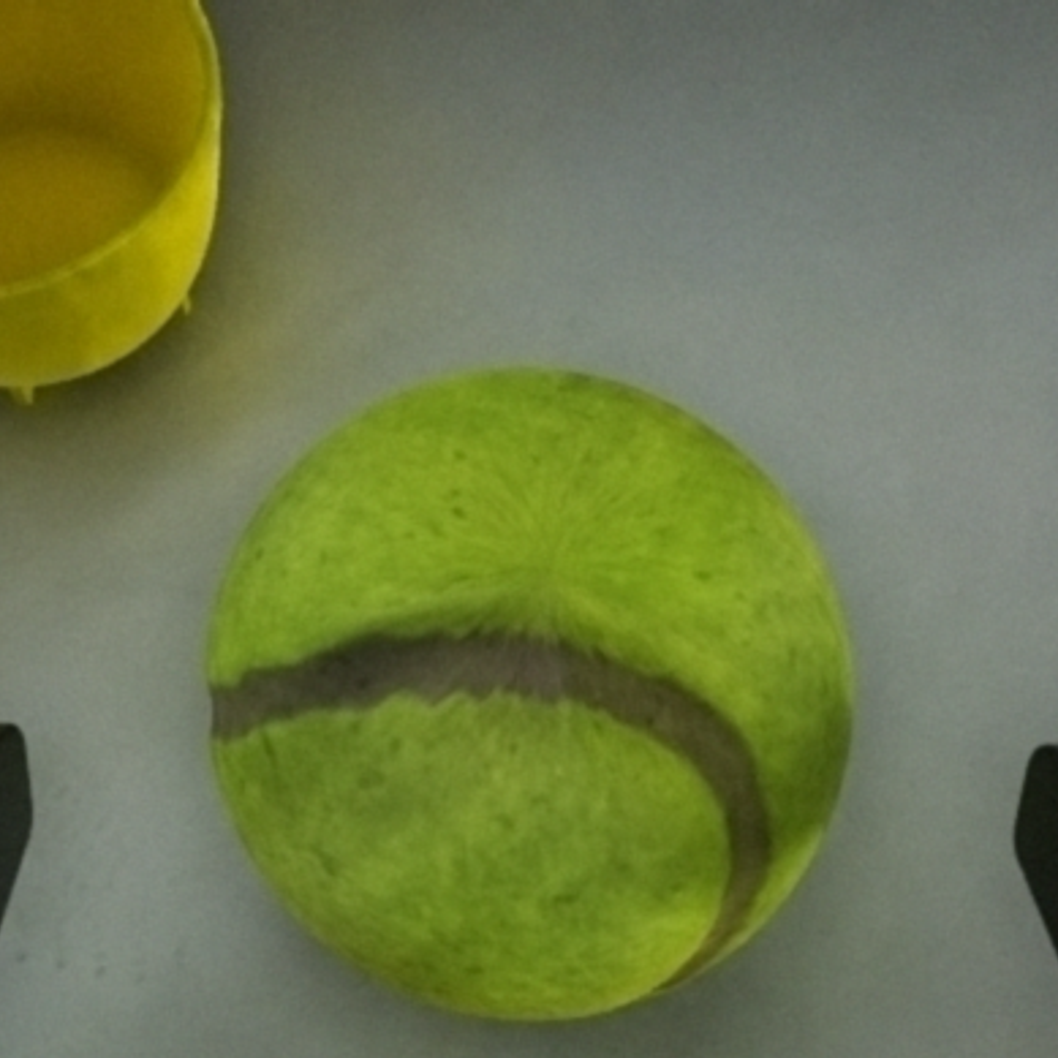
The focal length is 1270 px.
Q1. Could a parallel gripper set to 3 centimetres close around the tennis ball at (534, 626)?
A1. No.

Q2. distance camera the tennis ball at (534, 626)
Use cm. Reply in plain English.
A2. 9.7 centimetres.

